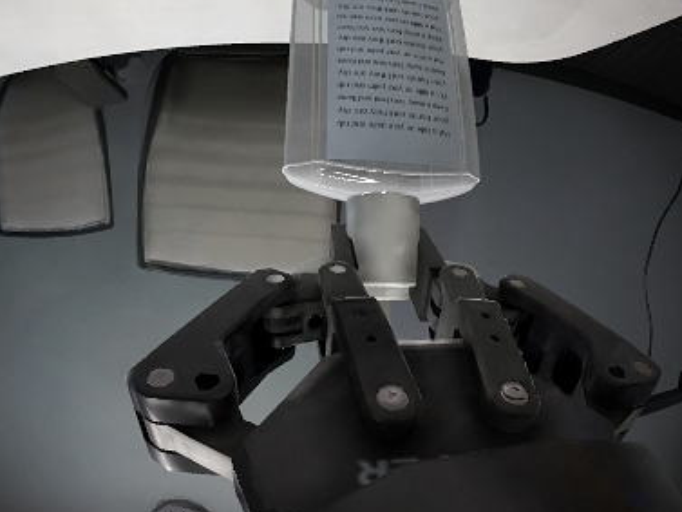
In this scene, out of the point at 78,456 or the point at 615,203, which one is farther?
the point at 615,203

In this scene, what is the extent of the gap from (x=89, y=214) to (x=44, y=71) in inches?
19.99

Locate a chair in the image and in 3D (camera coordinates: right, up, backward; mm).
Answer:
(62, 161), at (-778, 283, -1014)

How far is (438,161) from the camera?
144 mm

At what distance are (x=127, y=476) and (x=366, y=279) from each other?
182.2 cm

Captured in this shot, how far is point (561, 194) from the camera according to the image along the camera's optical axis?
1.65 metres

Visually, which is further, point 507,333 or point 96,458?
point 96,458

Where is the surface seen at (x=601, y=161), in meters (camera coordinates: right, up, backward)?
(1.184, 0.442, -1.679)

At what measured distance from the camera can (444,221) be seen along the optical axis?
5.278 feet

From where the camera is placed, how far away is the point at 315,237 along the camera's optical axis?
40.86 inches

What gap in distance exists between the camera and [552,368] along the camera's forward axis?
114 millimetres

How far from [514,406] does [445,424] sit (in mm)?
14

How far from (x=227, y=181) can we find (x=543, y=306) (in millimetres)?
982

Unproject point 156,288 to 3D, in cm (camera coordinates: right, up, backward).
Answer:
(-70.1, -11.8, -152.4)

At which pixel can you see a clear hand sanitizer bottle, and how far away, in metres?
[342, 127], 0.141 metres

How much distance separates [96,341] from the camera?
149.3 cm

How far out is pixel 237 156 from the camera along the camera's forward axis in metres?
1.01

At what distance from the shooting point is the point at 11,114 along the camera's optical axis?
98.9 cm
